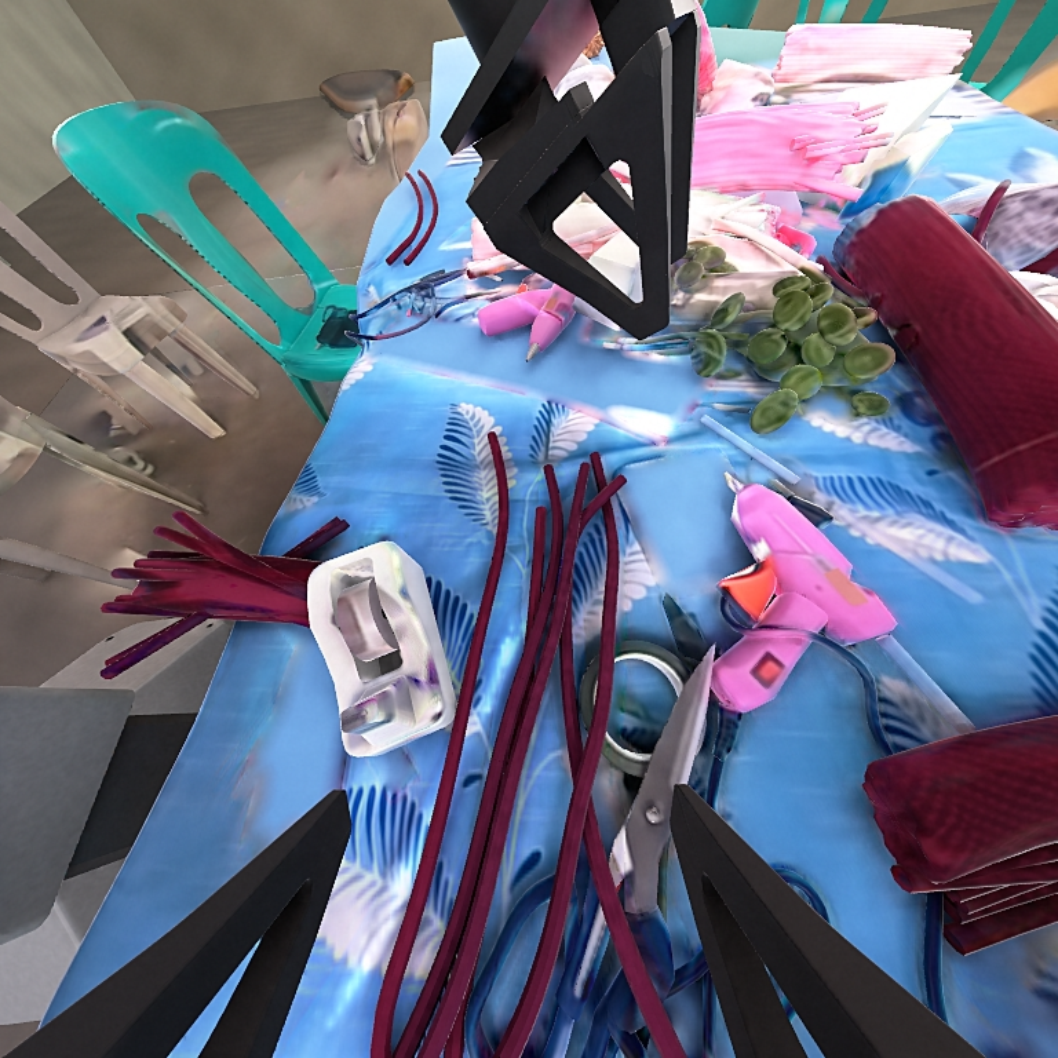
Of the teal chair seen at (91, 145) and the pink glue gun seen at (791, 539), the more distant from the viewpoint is the teal chair.
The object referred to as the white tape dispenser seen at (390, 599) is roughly 10.1cm long.
